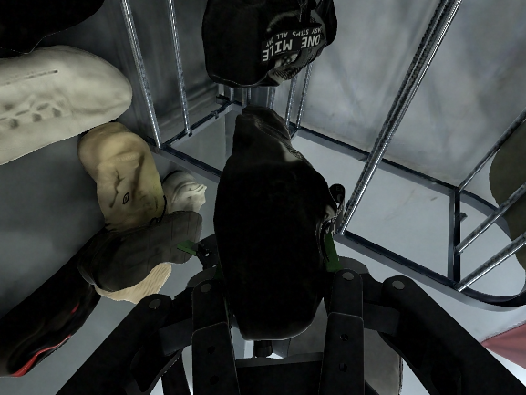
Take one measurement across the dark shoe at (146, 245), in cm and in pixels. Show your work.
Actual span ≈ 23.0 cm
Edges: (87, 281), (198, 214)
Apparent span = √((198 - 87)² + (281 - 214)²) = 130 px
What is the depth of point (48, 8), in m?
0.24
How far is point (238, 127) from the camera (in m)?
0.19
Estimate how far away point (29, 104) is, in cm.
26.1
